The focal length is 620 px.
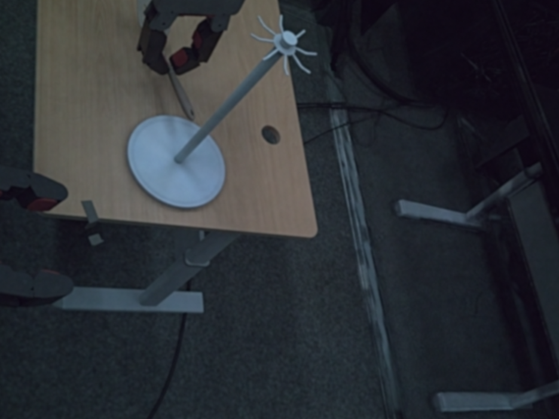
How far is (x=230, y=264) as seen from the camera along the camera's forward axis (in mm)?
1954

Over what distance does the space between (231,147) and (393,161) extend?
1342 millimetres

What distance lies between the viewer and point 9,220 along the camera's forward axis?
1.66 m

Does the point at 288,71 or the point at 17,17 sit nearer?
the point at 288,71

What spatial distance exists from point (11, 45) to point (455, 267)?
178.7cm

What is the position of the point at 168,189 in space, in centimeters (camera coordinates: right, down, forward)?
(-21.6, -3.8, 121.1)

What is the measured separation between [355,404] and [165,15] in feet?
4.47

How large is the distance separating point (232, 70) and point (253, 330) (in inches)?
32.45

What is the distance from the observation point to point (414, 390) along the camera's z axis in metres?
2.12

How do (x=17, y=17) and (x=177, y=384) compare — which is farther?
(x=17, y=17)

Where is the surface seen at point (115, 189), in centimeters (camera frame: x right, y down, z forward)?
(-30.7, -3.8, 116.5)

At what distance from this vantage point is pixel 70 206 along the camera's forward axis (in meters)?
1.10

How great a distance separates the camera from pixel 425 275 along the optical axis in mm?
2381

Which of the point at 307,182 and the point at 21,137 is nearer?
the point at 307,182

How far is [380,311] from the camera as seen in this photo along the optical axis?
216.4 cm

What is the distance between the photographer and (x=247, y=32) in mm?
1529

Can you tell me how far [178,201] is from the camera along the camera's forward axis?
1211mm

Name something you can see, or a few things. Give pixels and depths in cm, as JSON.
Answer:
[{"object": "white utensil stand", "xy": [170, 173], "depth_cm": 122.9}, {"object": "beige slotted spatula", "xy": [179, 90], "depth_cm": 126.1}]
